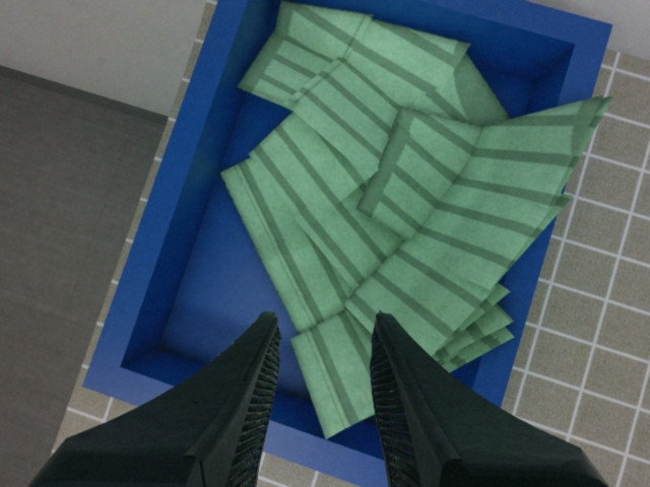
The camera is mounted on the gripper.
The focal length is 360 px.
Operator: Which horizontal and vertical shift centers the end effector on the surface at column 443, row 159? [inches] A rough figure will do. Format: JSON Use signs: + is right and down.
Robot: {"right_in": 4, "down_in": -1}
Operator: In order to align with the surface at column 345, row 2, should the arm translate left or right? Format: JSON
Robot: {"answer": "right"}
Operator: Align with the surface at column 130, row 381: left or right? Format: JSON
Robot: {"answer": "left"}
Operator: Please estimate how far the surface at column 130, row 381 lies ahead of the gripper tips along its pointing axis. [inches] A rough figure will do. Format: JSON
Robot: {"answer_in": 4}
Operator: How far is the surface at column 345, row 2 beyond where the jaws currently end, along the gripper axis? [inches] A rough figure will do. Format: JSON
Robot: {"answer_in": 10}
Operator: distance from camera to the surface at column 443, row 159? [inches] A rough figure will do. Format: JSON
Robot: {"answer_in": 12}
